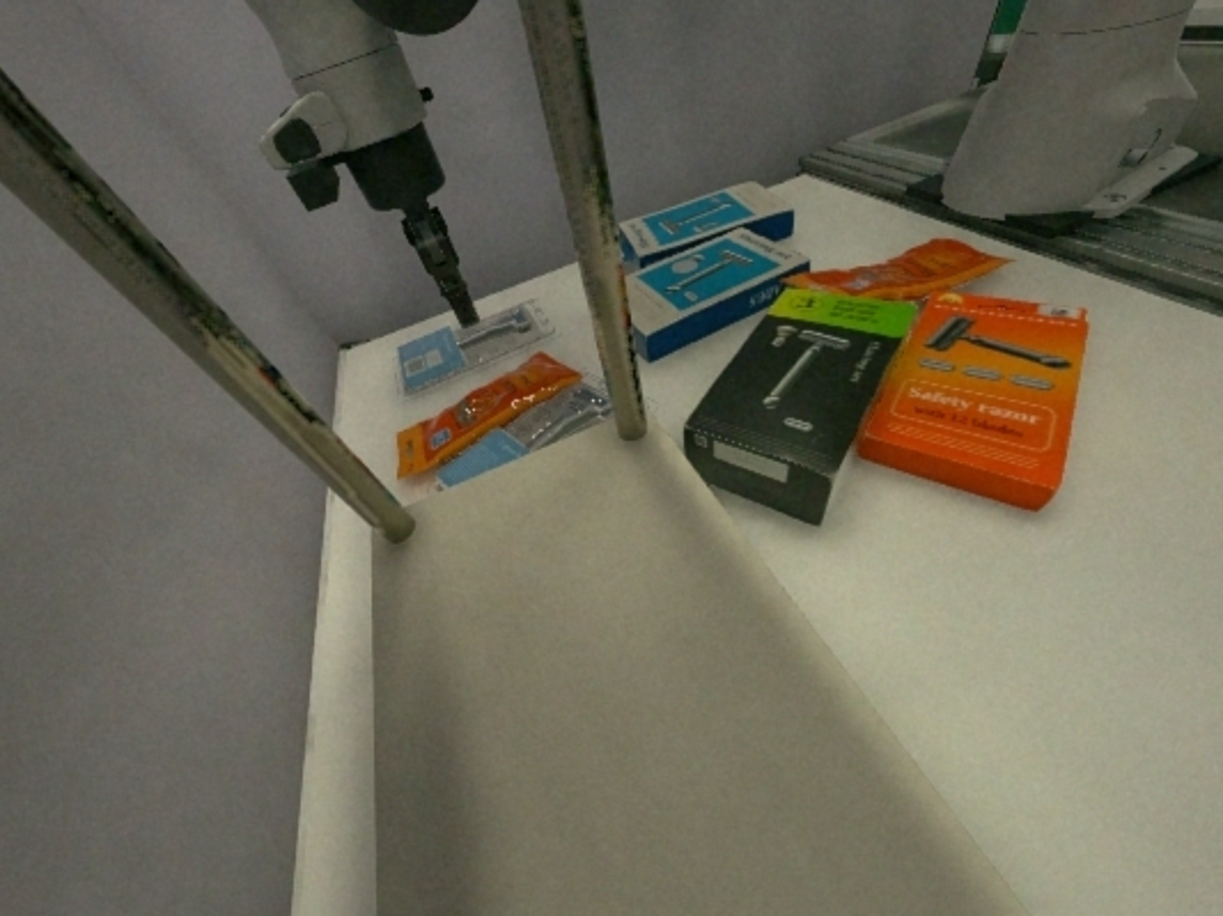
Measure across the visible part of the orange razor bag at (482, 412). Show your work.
True span ≈ 17.8 cm
Endpoints: (399, 460), (564, 365)
Span in pixels = √((564 - 399)² + (460 - 365)²) = 190 px
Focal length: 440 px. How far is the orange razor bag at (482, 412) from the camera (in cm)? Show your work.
Distance from the camera = focal length · true span / span in pixels = 440 · 17.8 / 190 = 41.2 cm
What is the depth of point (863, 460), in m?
0.314
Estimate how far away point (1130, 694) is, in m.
0.204
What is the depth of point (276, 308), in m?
0.502
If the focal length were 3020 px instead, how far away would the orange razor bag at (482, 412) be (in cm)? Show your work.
Distance from the camera = focal length · true span / span in pixels = 3020 · 17.8 / 190 = 282.9 cm
